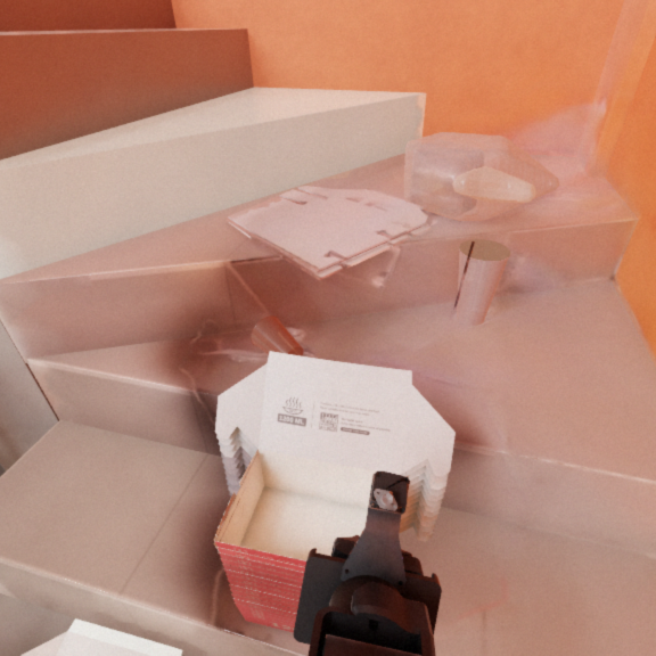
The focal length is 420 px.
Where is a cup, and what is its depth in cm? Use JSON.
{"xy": [477, 276], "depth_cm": 76.0}
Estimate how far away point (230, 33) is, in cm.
123.5
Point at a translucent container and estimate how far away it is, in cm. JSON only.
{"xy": [469, 178], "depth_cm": 70.2}
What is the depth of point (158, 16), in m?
1.290
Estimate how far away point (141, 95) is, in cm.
93.4
